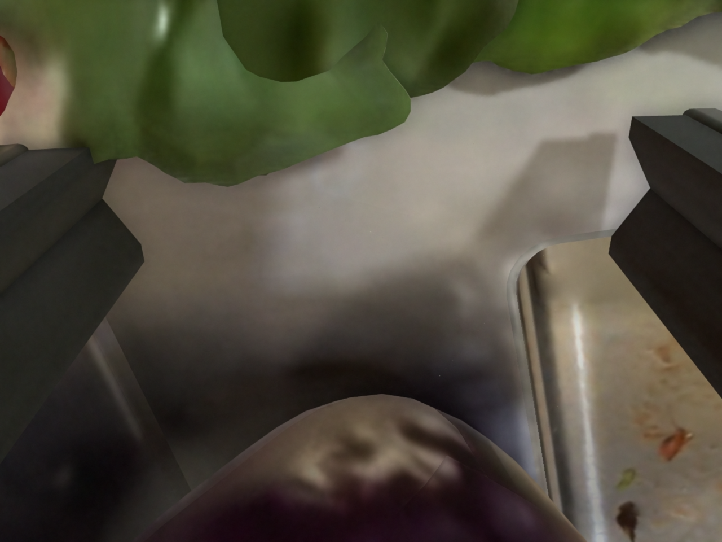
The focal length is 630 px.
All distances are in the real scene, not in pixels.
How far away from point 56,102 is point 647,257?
0.262 feet

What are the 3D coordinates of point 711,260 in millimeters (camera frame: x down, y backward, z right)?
(-1, -75, 42)

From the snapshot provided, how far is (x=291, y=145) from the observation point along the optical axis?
0.081 meters

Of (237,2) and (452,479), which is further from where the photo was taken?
(452,479)

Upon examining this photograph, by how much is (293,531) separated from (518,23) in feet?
0.277

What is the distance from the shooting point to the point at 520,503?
0.355ft

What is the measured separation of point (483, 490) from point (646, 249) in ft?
0.157

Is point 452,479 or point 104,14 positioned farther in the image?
point 452,479

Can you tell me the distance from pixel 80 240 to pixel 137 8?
0.032 meters

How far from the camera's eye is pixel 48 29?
7.2cm

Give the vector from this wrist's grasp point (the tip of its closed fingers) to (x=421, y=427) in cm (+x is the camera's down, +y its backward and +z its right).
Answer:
(4.6, -1.2, 0.9)

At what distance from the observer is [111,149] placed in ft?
0.267

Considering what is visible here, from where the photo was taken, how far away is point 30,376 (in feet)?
0.221

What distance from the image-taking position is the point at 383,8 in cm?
7.3

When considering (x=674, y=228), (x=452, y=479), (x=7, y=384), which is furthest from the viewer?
(x=452, y=479)

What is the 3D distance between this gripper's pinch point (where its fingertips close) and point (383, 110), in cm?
2.8

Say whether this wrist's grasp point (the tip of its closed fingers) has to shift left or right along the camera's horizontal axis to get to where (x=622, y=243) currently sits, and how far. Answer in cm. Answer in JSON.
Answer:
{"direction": "right", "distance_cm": 3.7}

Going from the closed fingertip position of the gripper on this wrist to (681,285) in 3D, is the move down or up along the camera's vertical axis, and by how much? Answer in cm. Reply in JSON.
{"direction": "down", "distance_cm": 1.9}

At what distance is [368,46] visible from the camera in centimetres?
7.5

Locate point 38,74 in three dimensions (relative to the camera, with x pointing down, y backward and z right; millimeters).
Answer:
(-24, -75, -39)

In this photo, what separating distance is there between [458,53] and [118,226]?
0.056m

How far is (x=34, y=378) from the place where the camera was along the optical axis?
6.8 centimetres

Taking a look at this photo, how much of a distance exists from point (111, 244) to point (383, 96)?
4.5cm

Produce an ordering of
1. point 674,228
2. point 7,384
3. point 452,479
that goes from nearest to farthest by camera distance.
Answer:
point 7,384 → point 674,228 → point 452,479

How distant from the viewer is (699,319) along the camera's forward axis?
7.3 centimetres

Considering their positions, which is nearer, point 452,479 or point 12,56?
point 12,56

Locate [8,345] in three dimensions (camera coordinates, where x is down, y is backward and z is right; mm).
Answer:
(8, -67, -37)
